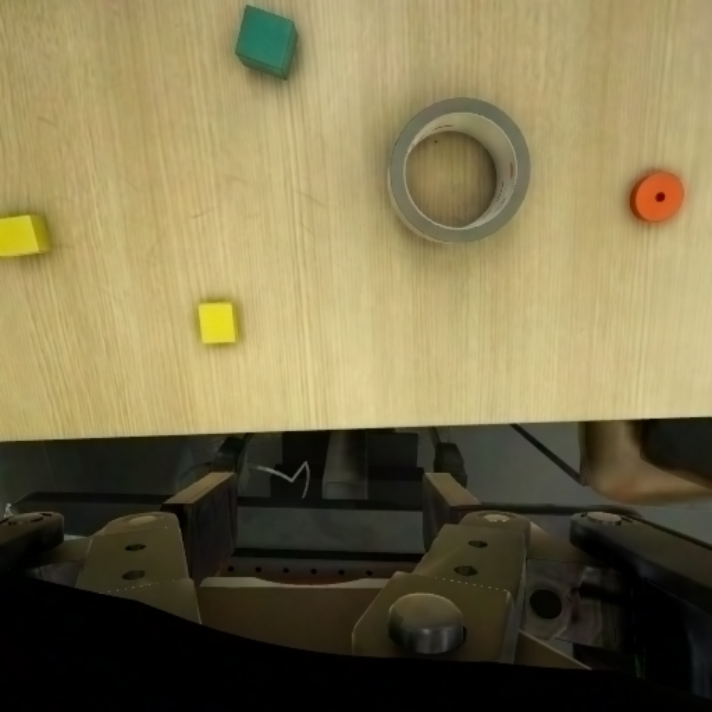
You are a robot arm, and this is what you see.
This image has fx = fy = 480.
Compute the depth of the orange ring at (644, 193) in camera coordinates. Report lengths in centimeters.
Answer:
36.0 centimeters
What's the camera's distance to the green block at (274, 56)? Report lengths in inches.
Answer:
13.0 inches
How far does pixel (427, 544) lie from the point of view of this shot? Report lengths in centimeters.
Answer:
12.8 centimeters
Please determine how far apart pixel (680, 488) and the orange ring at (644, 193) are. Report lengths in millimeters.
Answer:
529 millimeters
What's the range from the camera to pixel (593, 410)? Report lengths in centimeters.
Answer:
41.1 centimeters
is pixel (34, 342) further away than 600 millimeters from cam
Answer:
No
